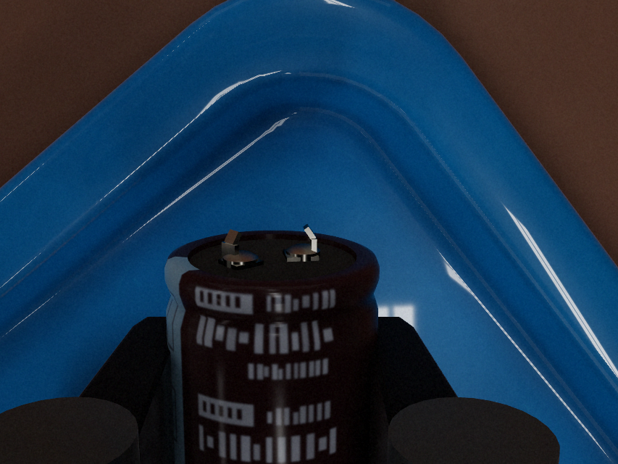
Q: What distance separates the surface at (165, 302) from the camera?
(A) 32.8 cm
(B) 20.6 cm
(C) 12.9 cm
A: (B)
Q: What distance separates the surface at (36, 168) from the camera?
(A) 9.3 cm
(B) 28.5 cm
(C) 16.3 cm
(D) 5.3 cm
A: (C)
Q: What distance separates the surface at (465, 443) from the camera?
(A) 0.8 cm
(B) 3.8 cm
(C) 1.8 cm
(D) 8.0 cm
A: (D)
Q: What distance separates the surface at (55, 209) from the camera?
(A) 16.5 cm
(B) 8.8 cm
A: (A)
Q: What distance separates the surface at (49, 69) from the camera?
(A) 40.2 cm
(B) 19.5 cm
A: (B)
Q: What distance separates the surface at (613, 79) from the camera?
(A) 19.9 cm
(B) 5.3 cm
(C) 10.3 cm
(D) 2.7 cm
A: (A)
